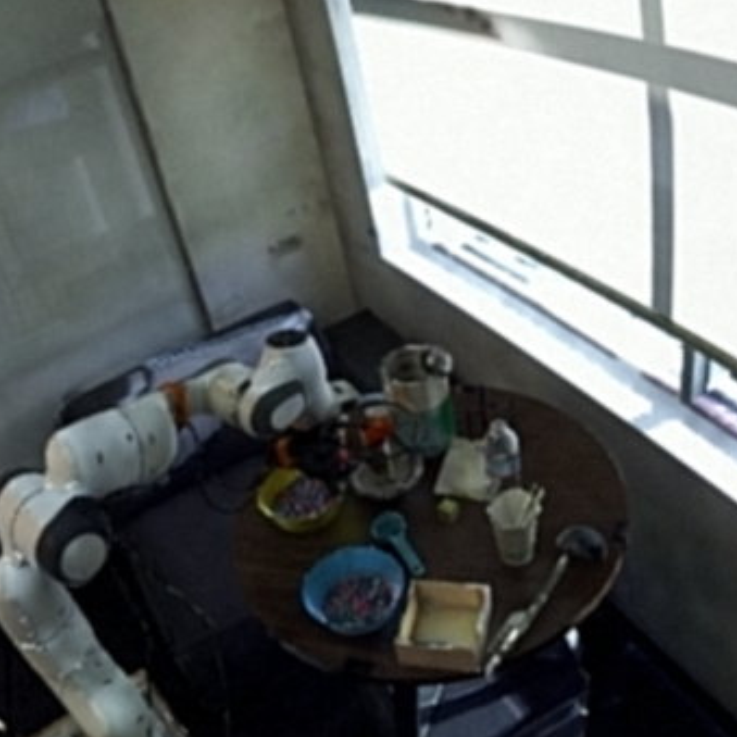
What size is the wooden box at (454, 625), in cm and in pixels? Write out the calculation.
True span ≈ 14.1 cm
Edge pixels: (400, 620), (486, 629)
Apparent span = sqrt((486 - 400)^2 + (629 - 620)^2) = 86 px
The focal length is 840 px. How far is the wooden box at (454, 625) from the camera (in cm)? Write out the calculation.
Distance from the camera = focal length * true span / apparent span = 840 * 14.1 / 86 = 137.7 cm
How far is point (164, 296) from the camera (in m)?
2.892
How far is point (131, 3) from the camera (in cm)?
232.7
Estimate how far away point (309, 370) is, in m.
1.320
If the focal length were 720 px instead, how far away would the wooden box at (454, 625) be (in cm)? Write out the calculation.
Distance from the camera = focal length * true span / apparent span = 720 * 14.1 / 86 = 118.0 cm
